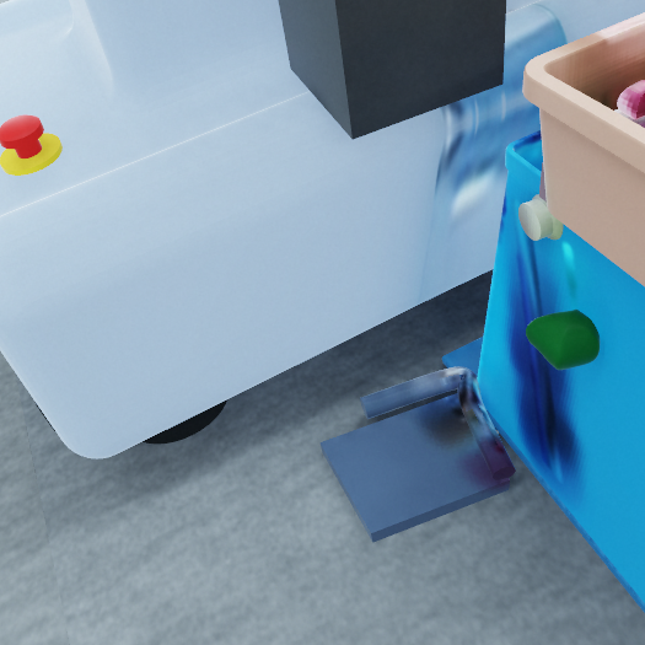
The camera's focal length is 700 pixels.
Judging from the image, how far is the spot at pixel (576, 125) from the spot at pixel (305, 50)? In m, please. 0.268 meters.
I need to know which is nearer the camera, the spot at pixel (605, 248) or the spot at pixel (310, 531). The spot at pixel (605, 248).
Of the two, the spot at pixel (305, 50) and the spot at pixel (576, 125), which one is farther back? The spot at pixel (305, 50).
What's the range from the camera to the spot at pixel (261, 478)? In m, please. 0.791 meters.
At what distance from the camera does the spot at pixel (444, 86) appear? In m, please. 0.556 meters.
